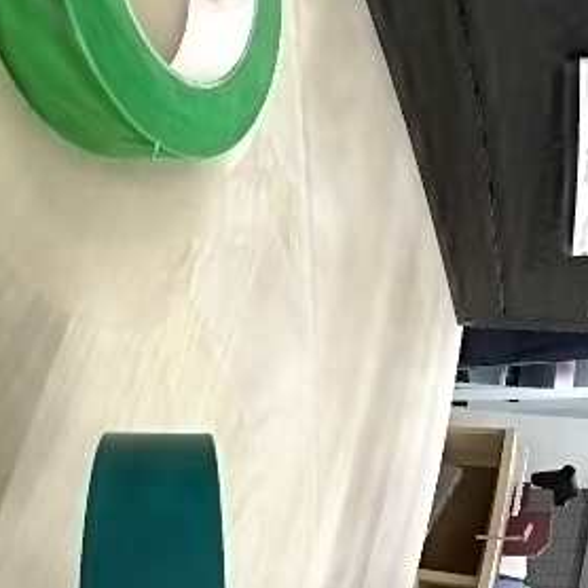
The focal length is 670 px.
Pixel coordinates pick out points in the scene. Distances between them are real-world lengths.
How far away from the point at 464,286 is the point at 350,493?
0.35 metres

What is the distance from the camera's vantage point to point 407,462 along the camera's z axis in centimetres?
60.4

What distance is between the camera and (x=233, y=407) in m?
0.26

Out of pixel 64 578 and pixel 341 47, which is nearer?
pixel 64 578

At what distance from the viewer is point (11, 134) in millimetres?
143

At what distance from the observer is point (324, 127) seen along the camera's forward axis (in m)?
0.34

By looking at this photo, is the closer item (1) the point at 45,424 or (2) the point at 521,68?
(1) the point at 45,424

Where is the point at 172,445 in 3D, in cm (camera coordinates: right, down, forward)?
(-1.9, 2.5, 10.8)

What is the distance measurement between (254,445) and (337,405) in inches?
4.37

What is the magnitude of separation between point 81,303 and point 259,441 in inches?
5.41

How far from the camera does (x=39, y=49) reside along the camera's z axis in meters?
0.13

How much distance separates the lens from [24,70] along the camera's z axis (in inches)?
5.38

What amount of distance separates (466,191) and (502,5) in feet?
0.69

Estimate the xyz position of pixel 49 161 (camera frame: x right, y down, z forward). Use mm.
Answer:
(-60, -32, 156)

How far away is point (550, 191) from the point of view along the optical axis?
0.53m

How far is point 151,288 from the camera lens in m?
0.20

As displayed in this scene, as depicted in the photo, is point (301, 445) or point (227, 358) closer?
point (227, 358)

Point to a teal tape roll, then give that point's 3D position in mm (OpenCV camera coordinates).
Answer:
(176,534), at (-15, 34, 90)
